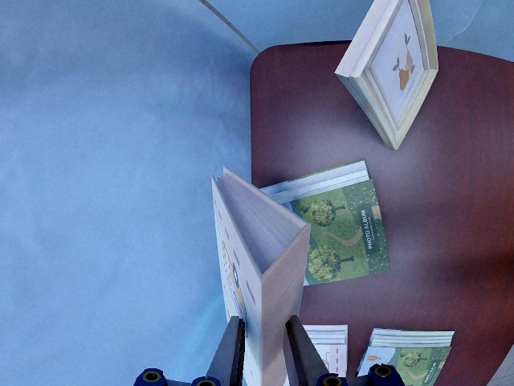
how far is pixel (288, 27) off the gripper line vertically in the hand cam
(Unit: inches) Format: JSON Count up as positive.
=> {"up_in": 12.6}
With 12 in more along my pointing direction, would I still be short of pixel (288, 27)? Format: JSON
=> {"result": false}
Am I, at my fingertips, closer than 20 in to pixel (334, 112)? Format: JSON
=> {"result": true}
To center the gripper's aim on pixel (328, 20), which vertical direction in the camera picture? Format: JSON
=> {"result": "up"}
